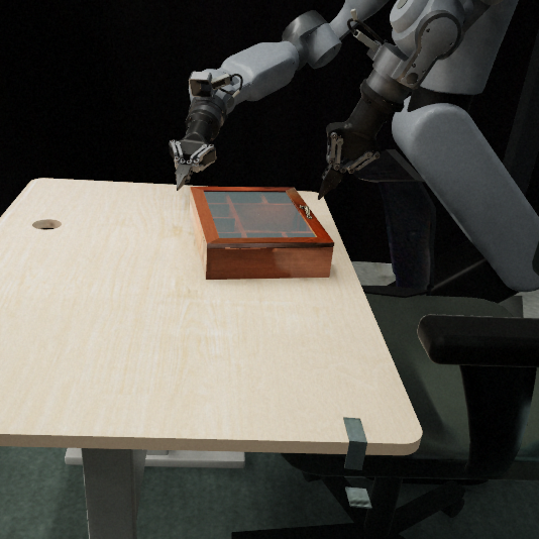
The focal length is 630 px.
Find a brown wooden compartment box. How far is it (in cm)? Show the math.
Pixel: (243, 234)
Edge pixels: (193, 233), (326, 233)
Apparent size = 326 - 193 = 133 px
True size: about 22.0 cm
Depth = focal length * true size / apparent size = 630 * 22.0 / 133 = 104.2 cm
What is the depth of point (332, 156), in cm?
97.9
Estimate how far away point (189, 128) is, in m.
1.239
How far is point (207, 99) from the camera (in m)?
1.262
